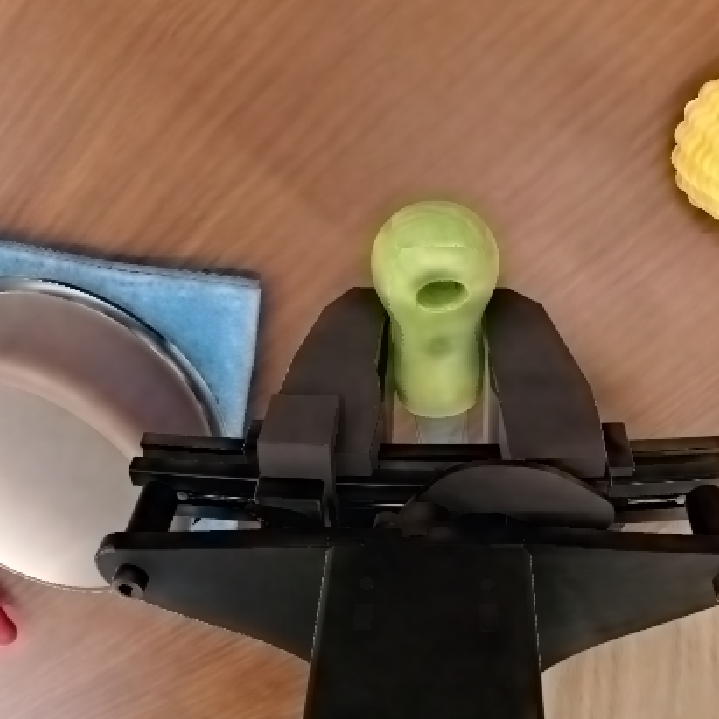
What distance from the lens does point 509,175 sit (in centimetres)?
18.7

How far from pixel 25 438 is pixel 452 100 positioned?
0.433ft

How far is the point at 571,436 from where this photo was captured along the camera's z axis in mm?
128

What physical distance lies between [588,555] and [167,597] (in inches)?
2.55

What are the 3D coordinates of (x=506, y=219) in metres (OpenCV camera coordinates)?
(0.035, -0.033, 0.193)

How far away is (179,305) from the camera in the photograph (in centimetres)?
20.9

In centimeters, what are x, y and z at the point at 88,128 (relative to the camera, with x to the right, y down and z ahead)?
(-6.6, -5.3, 19.0)

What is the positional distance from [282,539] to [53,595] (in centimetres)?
22.4

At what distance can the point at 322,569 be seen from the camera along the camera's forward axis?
0.396 ft

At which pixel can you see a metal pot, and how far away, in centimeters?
(72, 383), 19.2 centimeters

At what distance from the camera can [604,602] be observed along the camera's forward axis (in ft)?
0.397

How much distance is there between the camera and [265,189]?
19.5cm

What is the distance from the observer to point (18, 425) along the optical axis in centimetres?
19.8

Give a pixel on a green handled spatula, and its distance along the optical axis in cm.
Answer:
[427, 251], 14.0 cm

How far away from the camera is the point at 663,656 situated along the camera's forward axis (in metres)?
0.222

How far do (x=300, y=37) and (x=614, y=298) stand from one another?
10.0 centimetres
